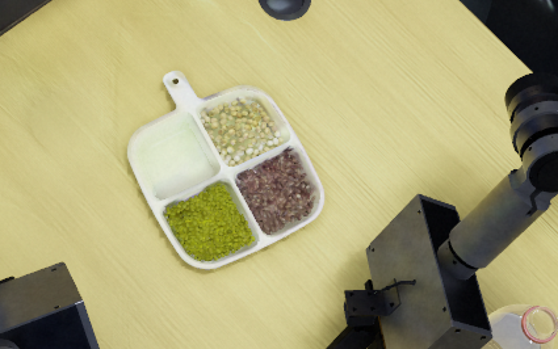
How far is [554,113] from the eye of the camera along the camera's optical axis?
0.906 m

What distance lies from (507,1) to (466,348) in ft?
3.492

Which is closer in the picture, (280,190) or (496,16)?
(280,190)

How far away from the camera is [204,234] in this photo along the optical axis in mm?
1172

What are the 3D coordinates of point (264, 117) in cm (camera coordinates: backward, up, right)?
(-122.4, 6.0, -1.5)

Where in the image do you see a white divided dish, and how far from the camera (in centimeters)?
(192,164), 120.5 centimeters

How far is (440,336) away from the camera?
3.059 feet

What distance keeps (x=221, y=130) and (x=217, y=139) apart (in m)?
0.010

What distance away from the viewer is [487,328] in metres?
0.945

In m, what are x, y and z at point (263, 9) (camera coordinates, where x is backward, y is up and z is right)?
(-1.280, 0.180, -0.017)

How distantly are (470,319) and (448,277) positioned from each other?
41mm

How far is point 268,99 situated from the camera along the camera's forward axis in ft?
4.010

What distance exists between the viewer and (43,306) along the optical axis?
34.83 inches

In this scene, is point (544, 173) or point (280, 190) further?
point (280, 190)

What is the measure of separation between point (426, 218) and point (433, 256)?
1.67 inches

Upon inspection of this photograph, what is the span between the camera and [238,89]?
1.222 metres

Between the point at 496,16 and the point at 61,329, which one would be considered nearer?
the point at 61,329

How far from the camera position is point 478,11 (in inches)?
85.65
